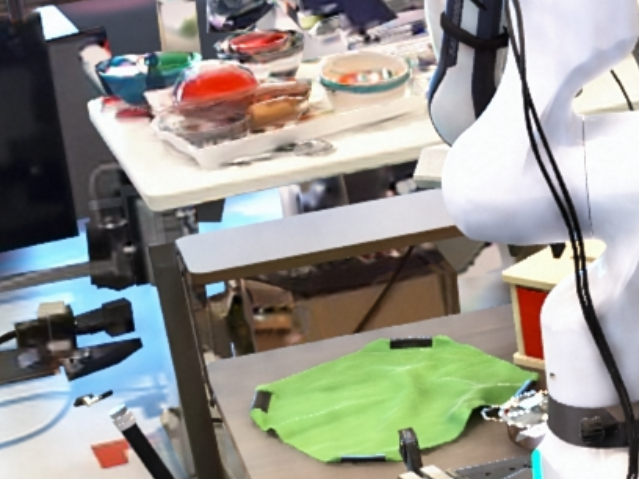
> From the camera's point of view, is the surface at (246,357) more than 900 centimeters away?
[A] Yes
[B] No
[B] No
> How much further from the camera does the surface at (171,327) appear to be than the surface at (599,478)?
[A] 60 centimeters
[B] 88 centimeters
[B] 88 centimeters
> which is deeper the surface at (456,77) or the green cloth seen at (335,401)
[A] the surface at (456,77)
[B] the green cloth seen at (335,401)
[B] the green cloth seen at (335,401)
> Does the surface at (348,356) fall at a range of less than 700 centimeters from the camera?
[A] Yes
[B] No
[A] Yes
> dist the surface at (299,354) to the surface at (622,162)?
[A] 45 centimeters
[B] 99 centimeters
[B] 99 centimeters
